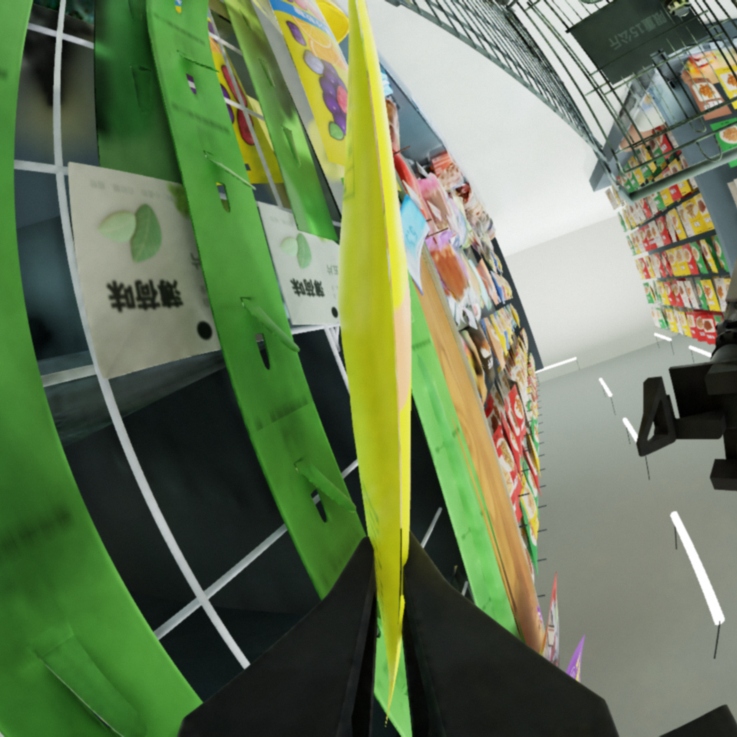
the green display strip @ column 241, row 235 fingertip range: 12.2 centimeters
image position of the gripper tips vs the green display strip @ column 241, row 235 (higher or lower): lower
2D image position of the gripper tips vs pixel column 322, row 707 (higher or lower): higher
